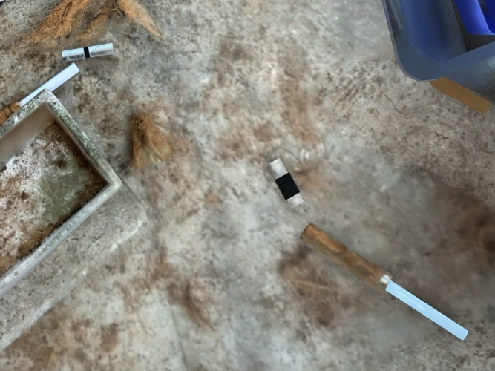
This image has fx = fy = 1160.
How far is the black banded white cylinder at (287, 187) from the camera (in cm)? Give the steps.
Physical span ≈ 8.7 cm
Opposite edges: (273, 161), (297, 204)
Span in pixels = √((297 − 273)² + (204 − 161)²) = 49 px
Depth = focal length × physical span ÷ span in pixels = 1160 × 8.7 ÷ 49 = 206.0 cm
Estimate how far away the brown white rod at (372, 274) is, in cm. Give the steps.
Physical span ≈ 33.8 cm
Opposite edges: (303, 229), (466, 335)
Span in pixels = √((466 − 303)² + (335 − 229)²) = 194 px
Depth = focal length × physical span ÷ span in pixels = 1160 × 33.8 ÷ 194 = 202.1 cm
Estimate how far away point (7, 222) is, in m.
1.996
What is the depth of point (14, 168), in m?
2.006
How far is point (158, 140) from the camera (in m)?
2.027
